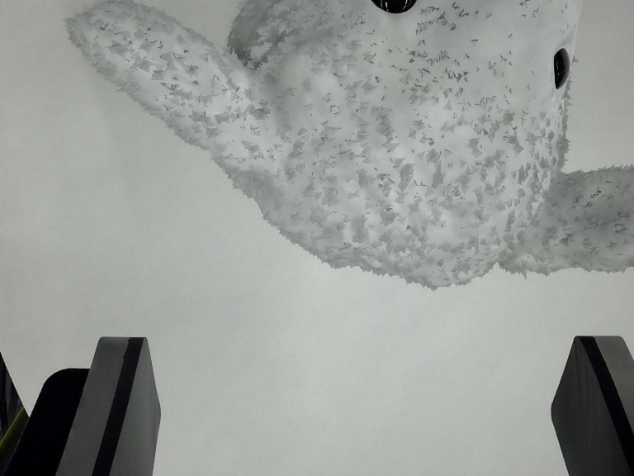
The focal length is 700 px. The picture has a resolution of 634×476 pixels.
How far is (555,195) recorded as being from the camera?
21.0 cm

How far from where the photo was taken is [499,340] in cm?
42.3

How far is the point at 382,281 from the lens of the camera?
409mm

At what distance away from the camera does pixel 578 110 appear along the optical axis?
35.8 cm

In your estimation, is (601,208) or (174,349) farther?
(174,349)

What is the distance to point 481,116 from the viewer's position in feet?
0.564

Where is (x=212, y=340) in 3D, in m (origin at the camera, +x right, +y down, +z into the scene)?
(-0.064, 0.063, 0.434)

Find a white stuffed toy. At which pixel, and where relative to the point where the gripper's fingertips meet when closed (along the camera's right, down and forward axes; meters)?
(445, 128), offset (0.024, -0.044, 0.041)

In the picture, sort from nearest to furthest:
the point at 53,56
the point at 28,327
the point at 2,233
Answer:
the point at 53,56 → the point at 2,233 → the point at 28,327

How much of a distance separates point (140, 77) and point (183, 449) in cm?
36.1

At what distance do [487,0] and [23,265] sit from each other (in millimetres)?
337

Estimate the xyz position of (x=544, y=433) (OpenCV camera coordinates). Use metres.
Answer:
(0.146, 0.125, 0.453)

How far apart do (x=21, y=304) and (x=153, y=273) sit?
8.8cm

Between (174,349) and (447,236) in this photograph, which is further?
(174,349)

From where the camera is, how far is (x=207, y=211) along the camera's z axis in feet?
1.294

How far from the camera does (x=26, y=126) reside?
14.85 inches

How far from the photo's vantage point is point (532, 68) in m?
0.171

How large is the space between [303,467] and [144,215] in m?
0.205
